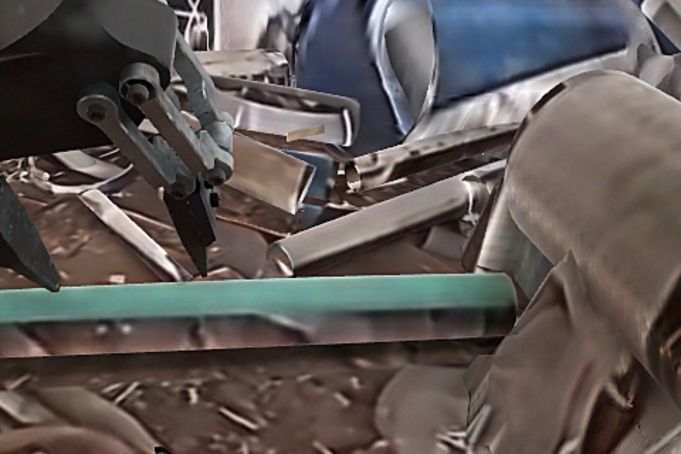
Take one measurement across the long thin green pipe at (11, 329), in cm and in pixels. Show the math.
Physical size ≈ 3.1 cm
Opposite edges: (10, 289), (13, 357)
Apparent size = √((13 - 10)² + (357 - 289)²) = 68 px
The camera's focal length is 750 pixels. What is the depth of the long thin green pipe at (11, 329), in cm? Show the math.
Depth = focal length · physical size / apparent size = 750 · 3.1 / 68 = 34.2 cm
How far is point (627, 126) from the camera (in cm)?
25.8
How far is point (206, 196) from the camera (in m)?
0.24
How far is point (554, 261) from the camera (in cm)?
30.9
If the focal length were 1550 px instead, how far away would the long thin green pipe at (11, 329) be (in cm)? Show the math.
Depth = focal length · physical size / apparent size = 1550 · 3.1 / 68 = 70.7 cm
